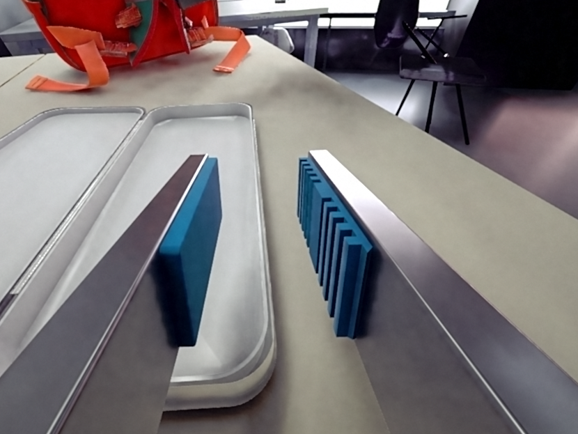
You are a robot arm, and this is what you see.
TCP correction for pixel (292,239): Right 18 mm and down 42 mm
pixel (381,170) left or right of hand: Right
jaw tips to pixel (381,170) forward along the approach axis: 83 mm
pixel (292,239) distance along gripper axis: 30 mm
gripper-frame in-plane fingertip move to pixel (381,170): Right 83 mm and down 25 mm
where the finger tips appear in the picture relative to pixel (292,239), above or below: Above
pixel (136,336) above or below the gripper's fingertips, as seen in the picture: Below
